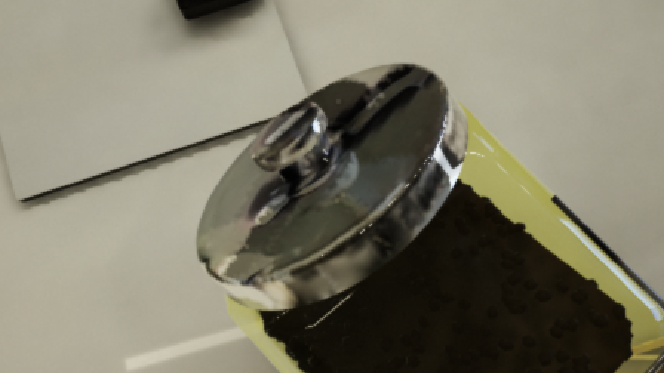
1. What's the range from the camera to point (117,135)?
That's 17.7 inches.
2. Point (117,135) from point (211,107), distance?
That's roughly 2.5 inches.
3. Depth comparison between point (366,240) and point (399,33): which is farther?
point (399,33)
4. Along the viewing direction, how far away is point (541,153)?
It's about 17.7 inches away.
5. Is point (283,270) at a shallower depth than point (57,199)? Reply YES or NO.
YES
6. How far away from the viewer does point (211,107) sit?
Close to 17.9 inches.
7. If you stretched a string from point (283,270) straight to point (366,240), how long would it be?
Somewhere around 1.3 inches.
